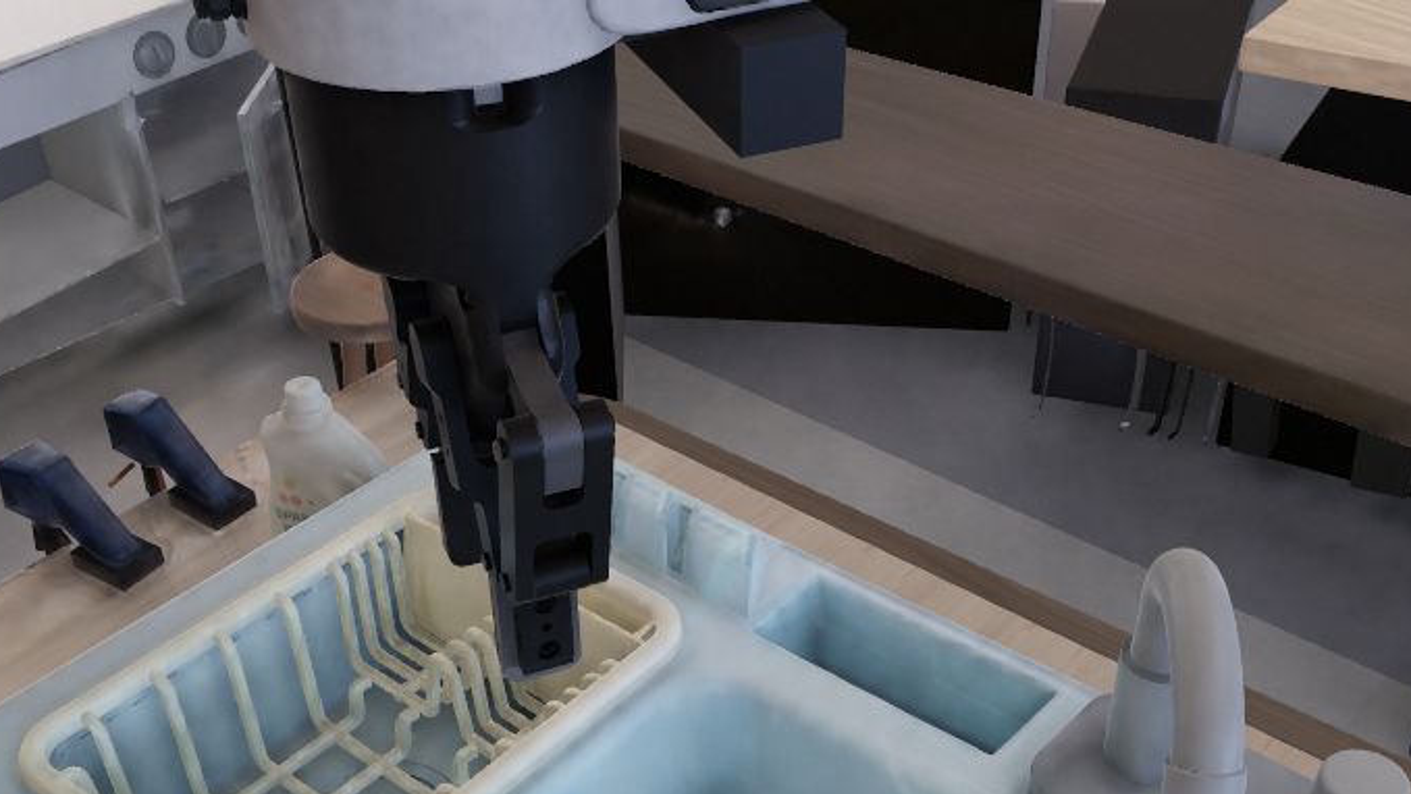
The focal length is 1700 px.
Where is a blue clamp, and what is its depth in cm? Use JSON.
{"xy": [30, 468], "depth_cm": 71.4}
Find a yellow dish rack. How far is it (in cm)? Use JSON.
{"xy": [441, 595], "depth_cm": 60.6}
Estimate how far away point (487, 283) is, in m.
0.381
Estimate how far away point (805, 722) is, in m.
0.529
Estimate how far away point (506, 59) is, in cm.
34.5
